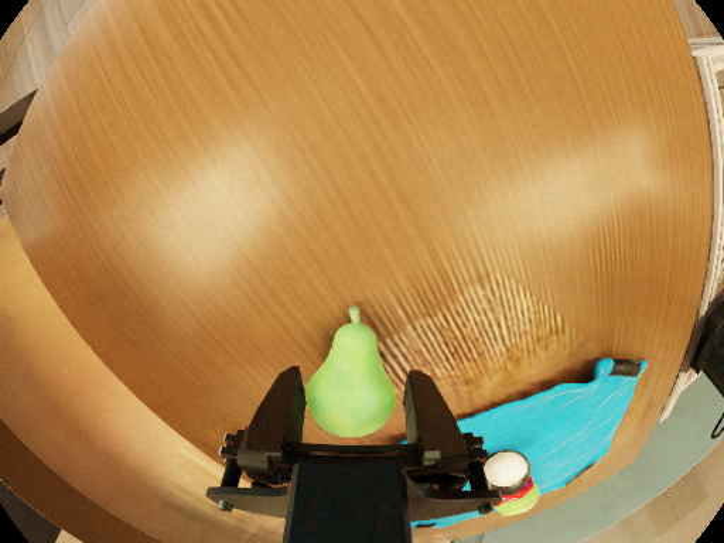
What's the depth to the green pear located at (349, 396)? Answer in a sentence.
The camera is separated from the green pear located at (349, 396) by 113 mm.
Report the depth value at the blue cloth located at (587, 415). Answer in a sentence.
The blue cloth located at (587, 415) is at a depth of 185 mm.
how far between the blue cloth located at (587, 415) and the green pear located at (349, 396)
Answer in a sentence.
Going straight from the blue cloth located at (587, 415) to the green pear located at (349, 396) covers 228 mm.
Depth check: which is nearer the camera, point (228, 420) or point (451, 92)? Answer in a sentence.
Comparing point (228, 420) and point (451, 92), the smaller distance from the camera belongs to point (451, 92).
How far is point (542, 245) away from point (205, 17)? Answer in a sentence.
Between point (542, 245) and point (205, 17), the distance is 178 mm.
